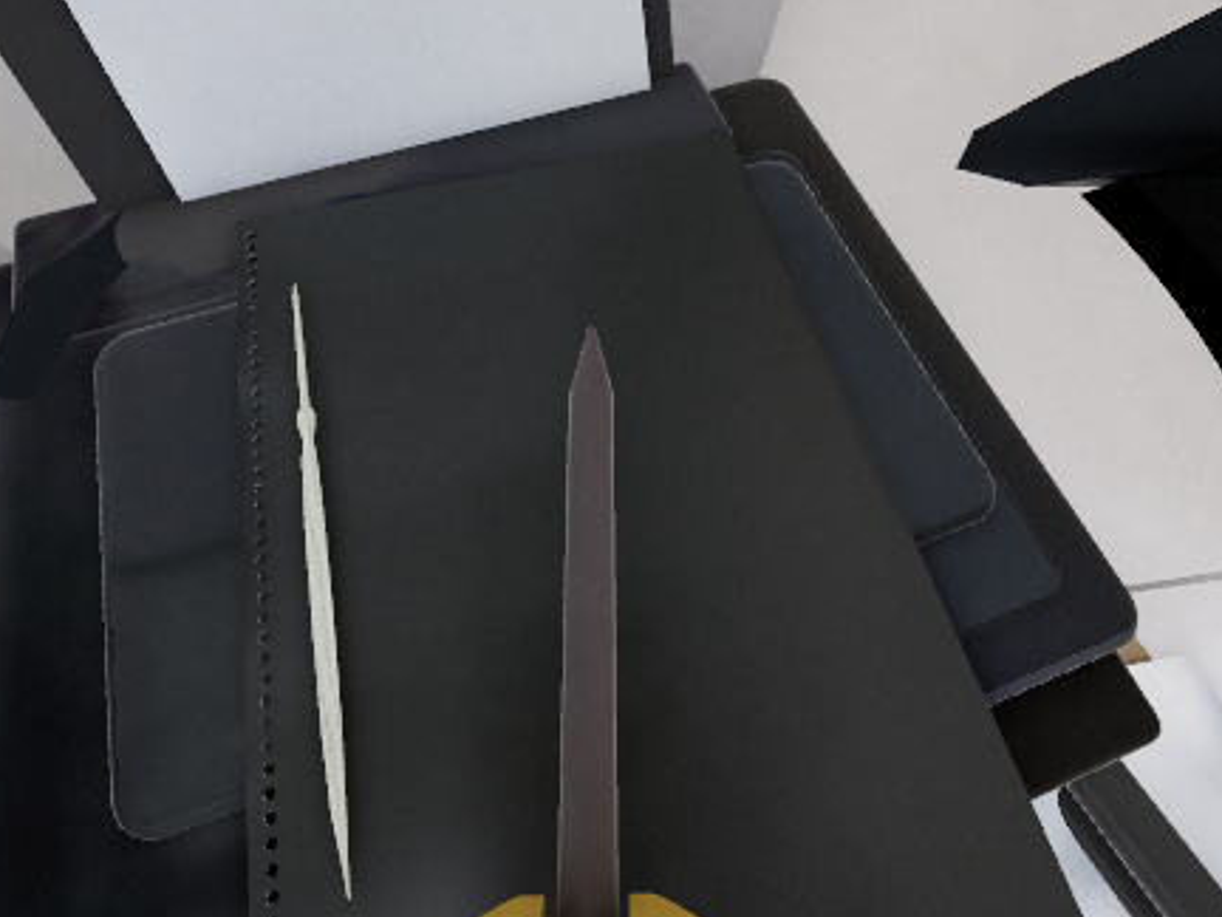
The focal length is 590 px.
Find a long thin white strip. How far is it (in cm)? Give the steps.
Position in the image: (318, 604)
Edge pixels: (294, 285), (345, 890)
Size in pixels = √((345 - 294)² + (890 - 285)²) = 607 px
Actual size ≈ 19.0 cm
Depth = focal length · actual size / size in pixels = 590 · 19.0 / 607 = 18.5 cm
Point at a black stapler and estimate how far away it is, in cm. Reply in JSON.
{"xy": [1118, 822], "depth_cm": 25.7}
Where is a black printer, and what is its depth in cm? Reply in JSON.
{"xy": [125, 476], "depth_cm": 19.8}
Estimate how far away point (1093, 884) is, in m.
0.275
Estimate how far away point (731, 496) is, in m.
0.197
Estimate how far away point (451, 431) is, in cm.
20.4
